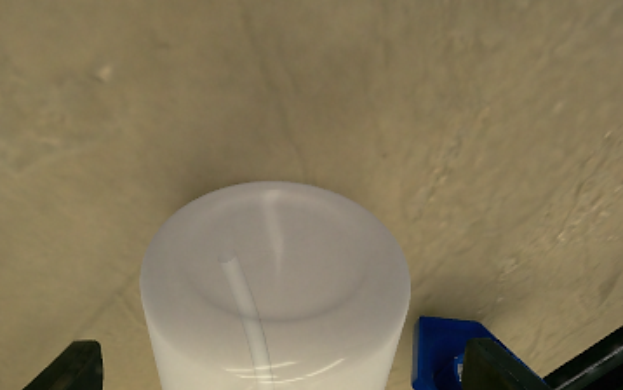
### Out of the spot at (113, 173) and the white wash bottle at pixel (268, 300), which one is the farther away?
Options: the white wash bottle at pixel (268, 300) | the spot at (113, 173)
the spot at (113, 173)

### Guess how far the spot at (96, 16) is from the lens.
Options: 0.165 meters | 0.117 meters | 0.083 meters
0.083 meters

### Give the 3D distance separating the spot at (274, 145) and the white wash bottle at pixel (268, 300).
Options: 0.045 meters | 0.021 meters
0.045 meters

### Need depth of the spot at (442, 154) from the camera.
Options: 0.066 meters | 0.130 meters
0.130 meters

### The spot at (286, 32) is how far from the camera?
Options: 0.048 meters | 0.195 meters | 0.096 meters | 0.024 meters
0.096 meters

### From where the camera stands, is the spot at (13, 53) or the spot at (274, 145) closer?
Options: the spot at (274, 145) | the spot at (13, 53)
the spot at (13, 53)

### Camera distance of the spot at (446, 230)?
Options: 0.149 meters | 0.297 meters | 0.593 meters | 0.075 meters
0.149 meters

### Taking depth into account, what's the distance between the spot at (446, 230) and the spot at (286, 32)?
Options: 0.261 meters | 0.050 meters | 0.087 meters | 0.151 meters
0.087 meters

